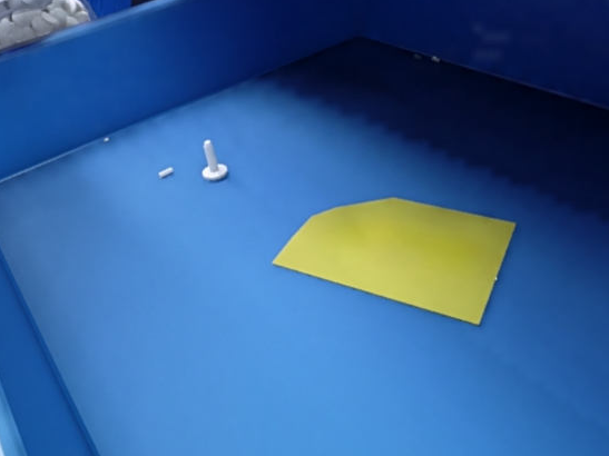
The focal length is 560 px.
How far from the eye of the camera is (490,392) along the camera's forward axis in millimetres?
201

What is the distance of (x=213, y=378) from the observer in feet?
0.72

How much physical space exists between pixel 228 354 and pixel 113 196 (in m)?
0.16

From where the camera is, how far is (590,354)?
0.684 feet

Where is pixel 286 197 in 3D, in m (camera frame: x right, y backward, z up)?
(-0.010, -0.314, 0.017)

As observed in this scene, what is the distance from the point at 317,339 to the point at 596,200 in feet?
0.52

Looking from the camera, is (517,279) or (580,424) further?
(517,279)

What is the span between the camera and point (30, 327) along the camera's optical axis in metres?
0.25

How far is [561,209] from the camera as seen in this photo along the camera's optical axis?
277 millimetres

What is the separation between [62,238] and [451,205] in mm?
212

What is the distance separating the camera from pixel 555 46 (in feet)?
1.19

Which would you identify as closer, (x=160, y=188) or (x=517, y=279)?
(x=517, y=279)

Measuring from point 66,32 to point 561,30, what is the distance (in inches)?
12.46

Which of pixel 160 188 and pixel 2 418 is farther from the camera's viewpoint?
pixel 160 188

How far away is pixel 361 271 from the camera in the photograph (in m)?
0.26

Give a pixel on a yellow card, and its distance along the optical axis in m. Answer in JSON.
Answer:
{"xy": [440, 258], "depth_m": 0.257}

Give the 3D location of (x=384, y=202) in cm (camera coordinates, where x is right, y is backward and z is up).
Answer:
(4.2, -29.6, 1.3)

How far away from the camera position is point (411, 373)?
0.21m
